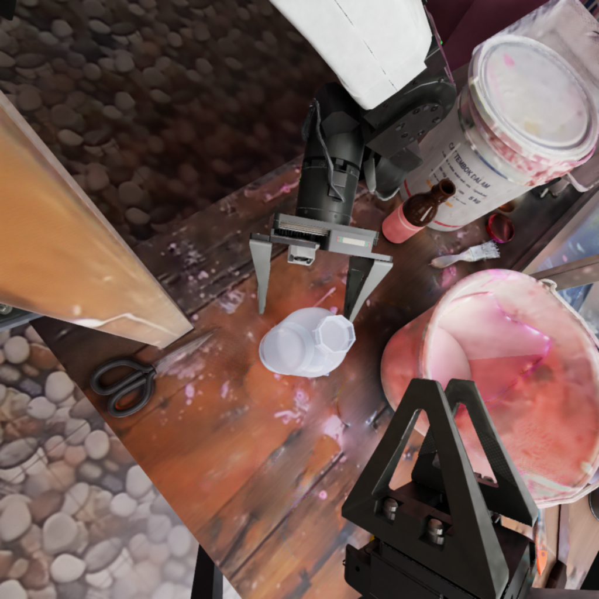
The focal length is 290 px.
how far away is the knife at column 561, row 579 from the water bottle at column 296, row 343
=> 57.1cm
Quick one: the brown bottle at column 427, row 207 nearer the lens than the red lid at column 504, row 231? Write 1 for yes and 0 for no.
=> 1
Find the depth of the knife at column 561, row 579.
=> 42.0cm
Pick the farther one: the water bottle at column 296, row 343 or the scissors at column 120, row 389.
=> The scissors
